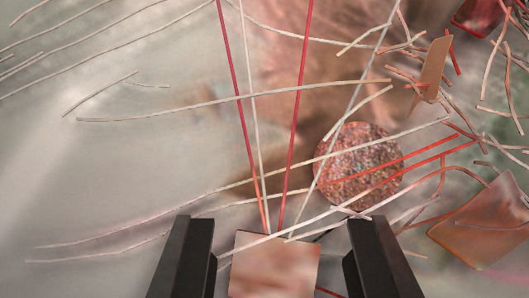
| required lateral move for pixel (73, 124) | left |
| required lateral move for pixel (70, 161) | left |
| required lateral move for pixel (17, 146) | left |
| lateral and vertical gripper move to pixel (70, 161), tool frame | 7.8 cm to the left, 1.2 cm up |
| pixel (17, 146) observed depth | 16.2 cm |
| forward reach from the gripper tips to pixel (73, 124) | 4.0 cm |
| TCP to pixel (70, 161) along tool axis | 3.0 cm |
